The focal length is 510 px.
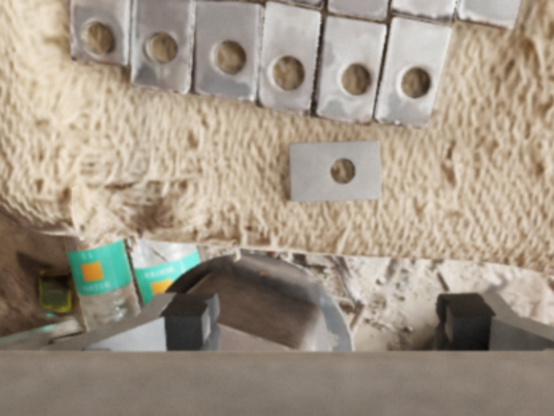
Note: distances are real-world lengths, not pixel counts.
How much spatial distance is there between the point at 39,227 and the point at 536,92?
8.39 inches

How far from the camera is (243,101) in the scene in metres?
0.219

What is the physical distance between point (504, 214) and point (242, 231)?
0.114m

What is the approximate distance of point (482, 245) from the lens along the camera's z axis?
217 mm

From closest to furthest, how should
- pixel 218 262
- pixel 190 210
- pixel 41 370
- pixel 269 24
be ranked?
pixel 41 370, pixel 269 24, pixel 190 210, pixel 218 262

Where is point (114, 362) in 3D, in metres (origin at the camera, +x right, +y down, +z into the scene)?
(-0.023, 0.022, 0.076)

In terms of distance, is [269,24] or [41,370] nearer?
[41,370]

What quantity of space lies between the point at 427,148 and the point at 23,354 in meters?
0.174

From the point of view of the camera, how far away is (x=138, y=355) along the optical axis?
0.259ft

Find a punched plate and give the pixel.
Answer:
(423, 0)

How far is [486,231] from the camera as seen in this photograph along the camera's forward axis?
21.4 centimetres

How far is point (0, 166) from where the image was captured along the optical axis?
0.222m

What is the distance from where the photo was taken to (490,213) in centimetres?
21.2

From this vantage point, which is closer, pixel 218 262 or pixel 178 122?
pixel 178 122

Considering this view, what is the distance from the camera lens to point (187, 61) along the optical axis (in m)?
0.211

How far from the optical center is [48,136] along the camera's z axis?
0.721 feet

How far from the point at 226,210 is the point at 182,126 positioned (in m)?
0.040

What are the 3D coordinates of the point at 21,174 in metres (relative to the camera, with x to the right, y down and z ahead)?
(-0.103, -0.013, 0.221)
